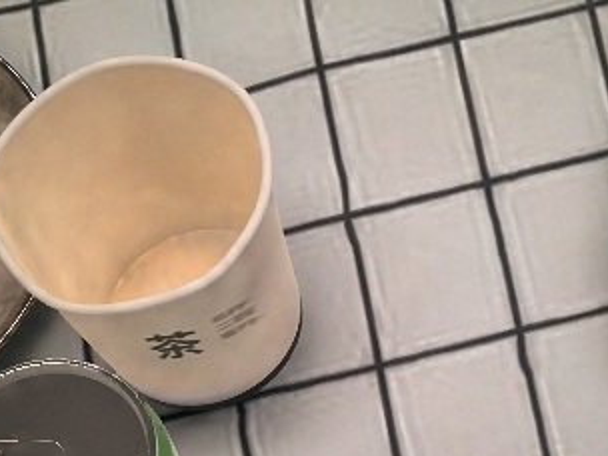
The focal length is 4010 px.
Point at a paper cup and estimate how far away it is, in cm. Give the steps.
Position in the image: (101, 173)
Opposite edges: (70, 322), (265, 127)
Apparent size = √((265 − 70)² + (322 − 127)²) = 276 px
Real size ≈ 6.8 cm
Distance from the camera = focal length × real size / apparent size = 4010 × 6.8 / 276 = 98.8 cm
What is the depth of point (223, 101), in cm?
100.5
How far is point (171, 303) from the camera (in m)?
0.98
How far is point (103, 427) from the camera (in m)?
0.89
